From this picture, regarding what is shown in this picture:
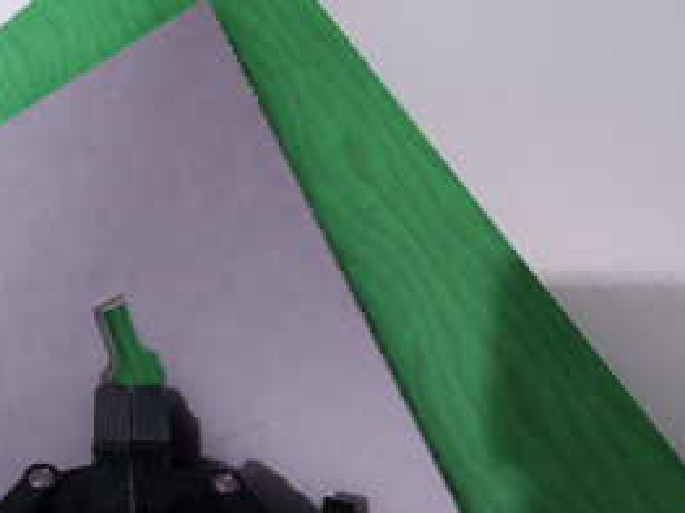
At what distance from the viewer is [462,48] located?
0.269 meters

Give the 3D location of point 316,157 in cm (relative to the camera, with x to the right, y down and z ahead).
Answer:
(-0.9, -2.4, 18.4)

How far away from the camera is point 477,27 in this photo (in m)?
0.270

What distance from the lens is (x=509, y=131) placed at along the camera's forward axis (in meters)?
0.259

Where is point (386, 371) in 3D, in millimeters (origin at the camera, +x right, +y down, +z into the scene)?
(7, 24, 161)

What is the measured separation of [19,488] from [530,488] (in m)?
0.100

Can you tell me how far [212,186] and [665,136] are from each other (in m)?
0.141

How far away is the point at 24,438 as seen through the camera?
167mm

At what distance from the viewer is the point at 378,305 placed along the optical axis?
172mm

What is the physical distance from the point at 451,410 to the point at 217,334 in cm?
5.1

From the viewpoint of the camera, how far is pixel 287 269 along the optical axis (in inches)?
6.69

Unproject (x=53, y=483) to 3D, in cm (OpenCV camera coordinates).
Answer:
(-5.5, 4.4, 12.7)

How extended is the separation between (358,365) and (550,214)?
110mm

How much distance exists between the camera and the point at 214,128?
0.597 feet

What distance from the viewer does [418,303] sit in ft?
0.563

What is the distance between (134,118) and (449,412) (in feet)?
0.345

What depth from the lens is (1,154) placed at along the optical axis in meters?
0.190
